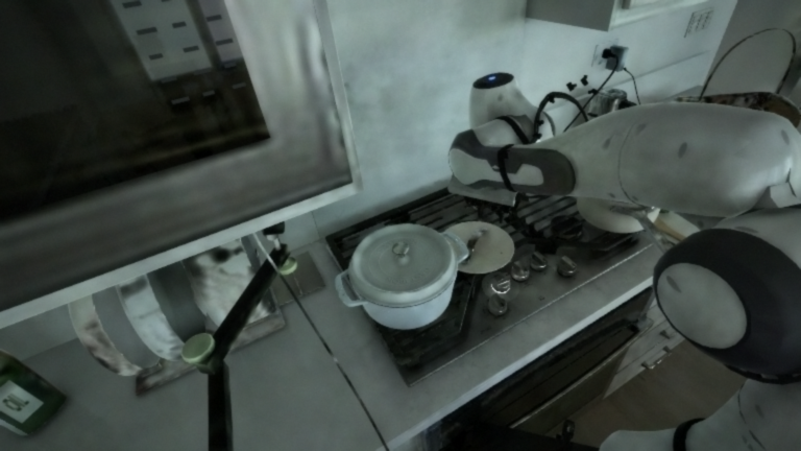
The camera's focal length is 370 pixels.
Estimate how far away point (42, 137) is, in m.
0.271
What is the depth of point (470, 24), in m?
1.022
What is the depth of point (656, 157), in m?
0.346
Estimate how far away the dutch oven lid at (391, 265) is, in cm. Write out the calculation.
True size: about 23.3 cm
Edge pixels: (349, 265), (457, 265)
Size in pixels = 457 - 349 = 108 px
Distance from the camera = focal length * true size / size in pixels = 370 * 23.3 / 108 = 79.8 cm
